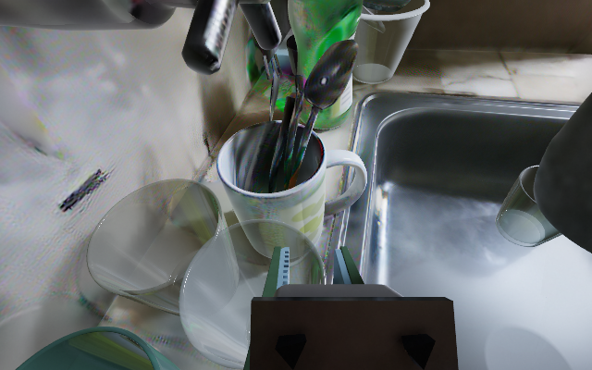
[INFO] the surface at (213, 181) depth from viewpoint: 32 cm
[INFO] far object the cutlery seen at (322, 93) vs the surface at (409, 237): the surface at (409, 237)
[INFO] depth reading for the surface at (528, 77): 42 cm
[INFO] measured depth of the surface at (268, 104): 42 cm
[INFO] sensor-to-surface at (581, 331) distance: 30 cm
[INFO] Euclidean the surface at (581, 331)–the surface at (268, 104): 47 cm
